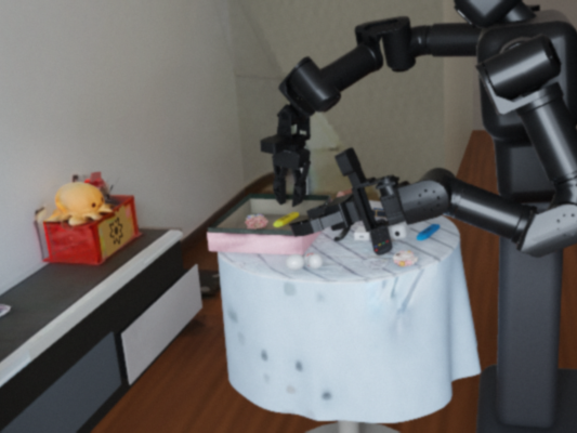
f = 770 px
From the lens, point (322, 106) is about 1.87 meters away.
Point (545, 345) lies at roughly 1.76 meters from the camera.
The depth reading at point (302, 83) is 1.87 meters.
